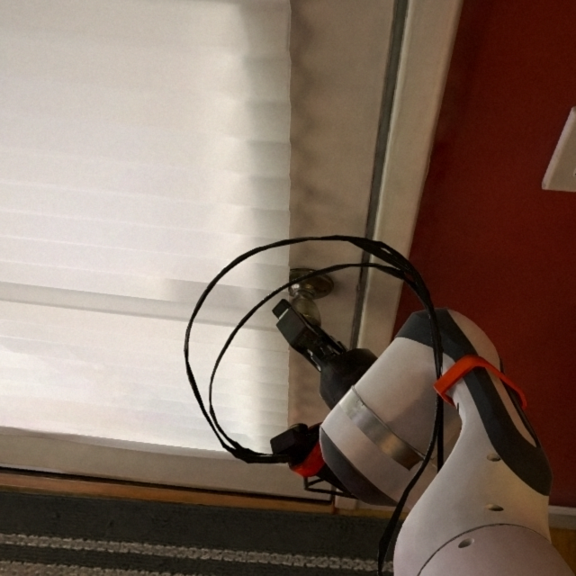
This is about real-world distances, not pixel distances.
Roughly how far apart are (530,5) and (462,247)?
0.374m

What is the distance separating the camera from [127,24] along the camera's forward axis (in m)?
0.827

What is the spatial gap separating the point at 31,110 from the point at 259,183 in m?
0.225

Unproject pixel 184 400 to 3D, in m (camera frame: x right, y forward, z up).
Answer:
(-0.152, 1.513, -0.164)

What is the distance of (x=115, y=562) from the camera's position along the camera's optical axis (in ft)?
6.324

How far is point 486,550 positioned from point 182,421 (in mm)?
1005

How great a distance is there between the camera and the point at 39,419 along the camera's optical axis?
1.703 metres

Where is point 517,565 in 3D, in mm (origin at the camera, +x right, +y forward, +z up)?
(139, 627, -168)

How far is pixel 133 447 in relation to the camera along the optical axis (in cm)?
176.0

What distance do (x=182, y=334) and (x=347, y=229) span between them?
12.87 inches

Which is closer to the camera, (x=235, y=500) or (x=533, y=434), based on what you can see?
(x=533, y=434)

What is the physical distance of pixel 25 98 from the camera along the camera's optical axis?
93.3 centimetres

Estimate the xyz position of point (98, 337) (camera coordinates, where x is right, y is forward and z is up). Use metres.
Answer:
(-0.250, 1.367, -0.065)

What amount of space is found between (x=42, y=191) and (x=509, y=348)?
63.2 cm

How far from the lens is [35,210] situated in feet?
3.580

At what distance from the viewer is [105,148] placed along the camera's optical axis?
0.982 metres

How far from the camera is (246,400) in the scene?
1.496 metres

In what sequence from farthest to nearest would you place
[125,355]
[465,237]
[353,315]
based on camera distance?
1. [125,355]
2. [353,315]
3. [465,237]

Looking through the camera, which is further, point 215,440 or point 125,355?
point 215,440

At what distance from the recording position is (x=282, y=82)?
86.9 cm

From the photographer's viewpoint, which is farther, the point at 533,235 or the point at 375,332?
the point at 375,332

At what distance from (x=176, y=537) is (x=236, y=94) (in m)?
1.250

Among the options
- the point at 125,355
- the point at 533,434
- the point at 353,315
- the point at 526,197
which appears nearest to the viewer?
the point at 533,434
